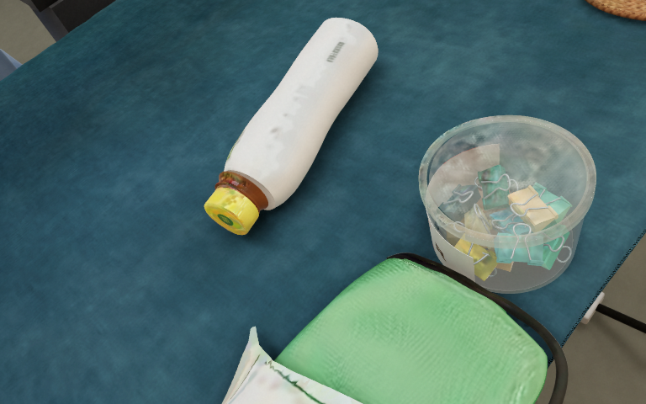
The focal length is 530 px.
Input: Any idea how far the white bottle at (330,74) is from the surface at (543,335)? Give it in centimeters. Digits only.
Output: 26.7
Input: Report the depth value at the white bottle at (330,74). Give it in centimeters. Digits only.
Output: 46.0
Input: So how far away from us is the surface at (502,361) in this picture? Give it in centimeters. Digits only.
Output: 31.5
Input: What's the depth to the surface at (240,199)? Give it in centimeters. Digits only.
Output: 40.6
Input: So which is further, the surface at (280,117) or the surface at (256,365)?
Output: surface at (280,117)
Input: please estimate depth for the surface at (533,374)
Give it in centimeters. Digits only.
Output: 30.8
